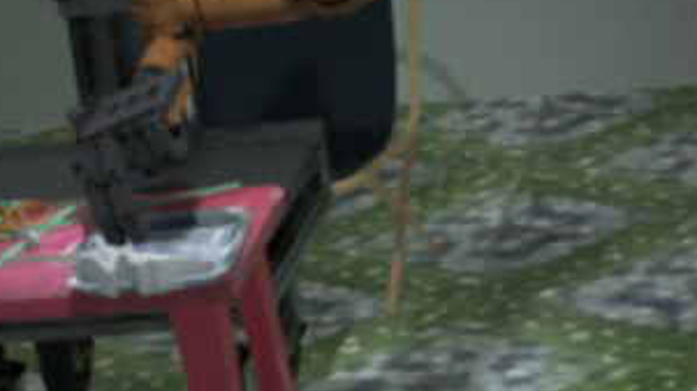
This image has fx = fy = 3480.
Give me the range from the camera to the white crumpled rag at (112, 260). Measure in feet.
It's 14.0 feet away.

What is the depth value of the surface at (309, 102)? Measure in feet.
Around 19.3 feet.

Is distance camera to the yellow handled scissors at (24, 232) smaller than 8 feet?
No.

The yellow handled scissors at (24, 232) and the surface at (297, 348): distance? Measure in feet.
It's about 3.0 feet.

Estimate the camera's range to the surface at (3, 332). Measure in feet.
About 16.1 feet.

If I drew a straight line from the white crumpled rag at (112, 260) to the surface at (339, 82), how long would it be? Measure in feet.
They're about 5.4 feet apart.

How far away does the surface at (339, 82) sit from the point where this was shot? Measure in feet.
The surface at (339, 82) sits about 19.3 feet away.

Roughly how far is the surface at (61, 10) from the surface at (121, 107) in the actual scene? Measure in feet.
It comes to 2.3 feet.

